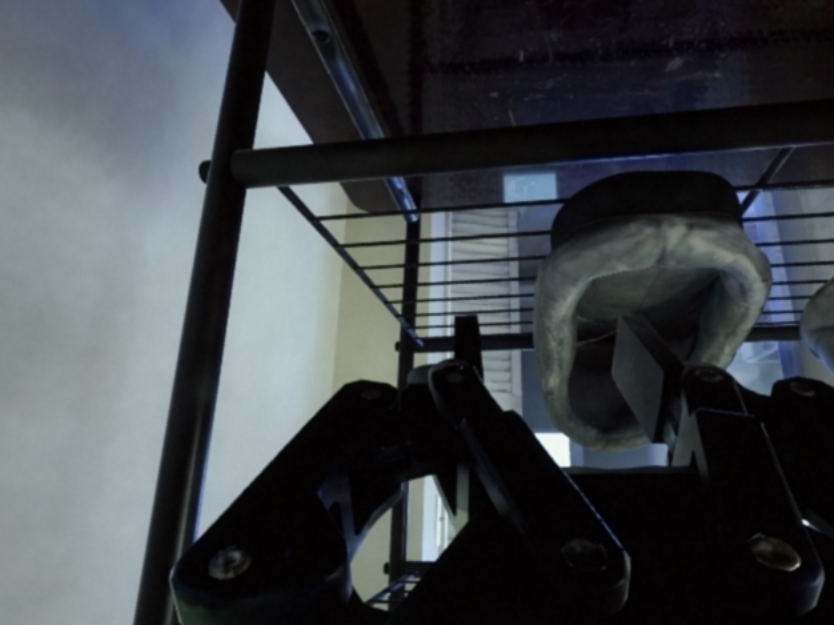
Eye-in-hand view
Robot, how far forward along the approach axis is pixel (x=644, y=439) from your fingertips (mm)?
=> 79mm
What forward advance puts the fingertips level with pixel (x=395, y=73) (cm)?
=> 23.7cm
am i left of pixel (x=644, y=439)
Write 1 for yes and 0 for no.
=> 1
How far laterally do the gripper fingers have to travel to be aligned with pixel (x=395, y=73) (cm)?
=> Left by 6.3cm
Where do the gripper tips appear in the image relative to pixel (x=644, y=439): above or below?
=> Above
